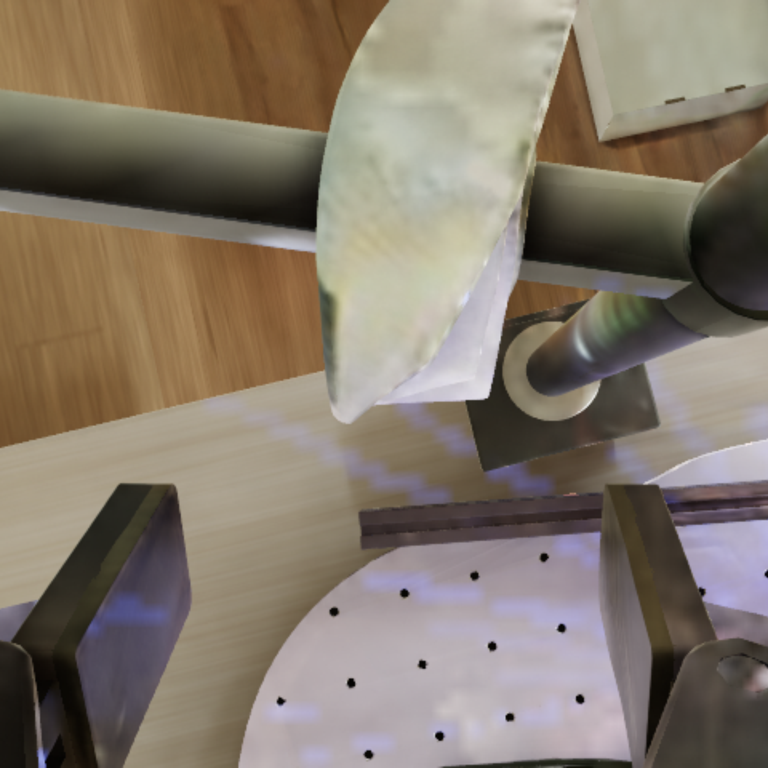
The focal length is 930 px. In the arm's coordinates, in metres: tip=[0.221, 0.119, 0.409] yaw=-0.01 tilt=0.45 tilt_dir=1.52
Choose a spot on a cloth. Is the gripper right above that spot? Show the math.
Cloth: at (440, 154)
Going straight down, the gripper lands at: (433, 457)
Offset right in the image ≈ 0.006 m
Offset up in the image ≈ 0.064 m
Image right, in the arm's axes = (cos(yaw), sin(yaw)) = (cos(-0.01), sin(-0.01)) = (1.000, -0.010)
Image up, in the arm's axes = (-sin(yaw), cos(yaw)) = (0.010, 1.000)
Move = offset right × image right + offset up × image up = 0.006 × (1.000, -0.010) + 0.064 × (0.010, 1.000) = (0.007, 0.064) m
New position = tip + move = (0.221, 0.119) + (0.007, 0.064) = (0.228, 0.183) m
Length of the move = √(0.007² + 0.064²) = 0.064 m
Lined up (within 0.02 m)? 0.064 ≥ 0.02, so no
